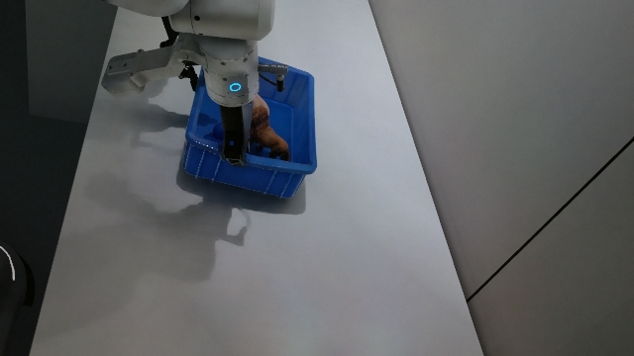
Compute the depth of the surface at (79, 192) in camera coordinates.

0.693 m

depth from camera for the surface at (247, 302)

0.668 m

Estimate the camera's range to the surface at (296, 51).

1.078 m

